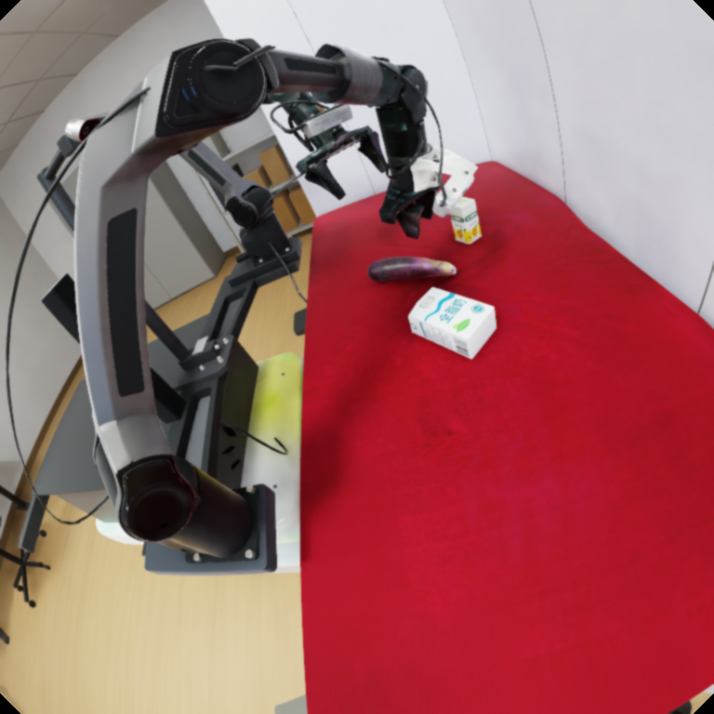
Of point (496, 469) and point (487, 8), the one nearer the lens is point (496, 469).
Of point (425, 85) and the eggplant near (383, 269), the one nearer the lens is point (425, 85).
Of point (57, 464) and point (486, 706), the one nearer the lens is point (486, 706).
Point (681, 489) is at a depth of 206 mm.
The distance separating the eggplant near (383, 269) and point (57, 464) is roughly 918 mm.
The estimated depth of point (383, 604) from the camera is 260 mm.
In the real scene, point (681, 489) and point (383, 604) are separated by 320 mm, point to point.
